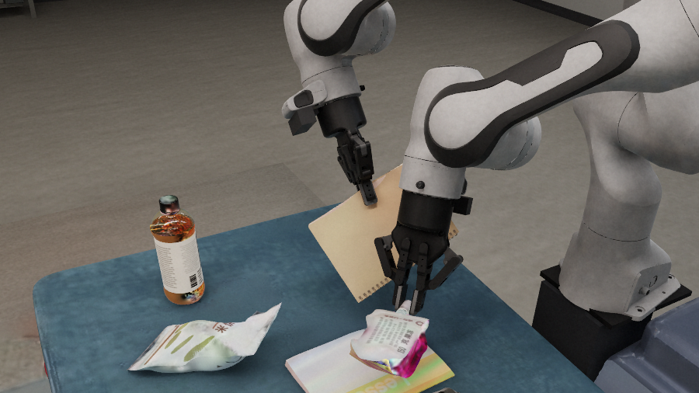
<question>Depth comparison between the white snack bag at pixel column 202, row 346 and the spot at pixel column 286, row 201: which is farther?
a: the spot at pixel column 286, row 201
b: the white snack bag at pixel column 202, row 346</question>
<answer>a</answer>
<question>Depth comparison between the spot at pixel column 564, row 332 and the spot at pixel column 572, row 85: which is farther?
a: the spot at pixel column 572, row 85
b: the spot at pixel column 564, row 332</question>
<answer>b</answer>
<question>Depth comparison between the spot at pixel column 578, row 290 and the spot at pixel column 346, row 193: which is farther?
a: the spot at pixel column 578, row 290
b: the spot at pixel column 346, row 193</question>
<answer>b</answer>
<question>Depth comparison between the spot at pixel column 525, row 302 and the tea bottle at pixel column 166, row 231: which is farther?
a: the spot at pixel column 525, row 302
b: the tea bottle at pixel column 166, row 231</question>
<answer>a</answer>
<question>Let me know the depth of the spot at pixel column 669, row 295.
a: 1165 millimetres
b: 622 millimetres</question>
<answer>a</answer>
